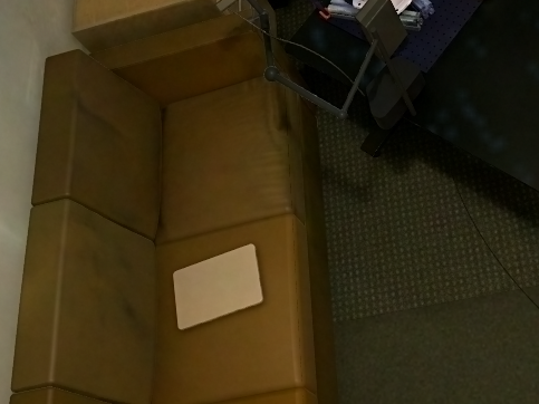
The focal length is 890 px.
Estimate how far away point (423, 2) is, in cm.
282.1
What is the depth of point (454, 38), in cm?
277.6
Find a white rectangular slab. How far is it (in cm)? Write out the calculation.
Location: (233, 288)
Endpoints: (175, 301), (259, 272)
Size in pixels = √((259 - 175)² + (301 - 272)²) = 89 px
Real size ≈ 30.7 cm
Distance from the camera = focal length × real size / size in pixels = 890 × 30.7 / 89 = 307.0 cm
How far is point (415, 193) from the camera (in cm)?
340.4
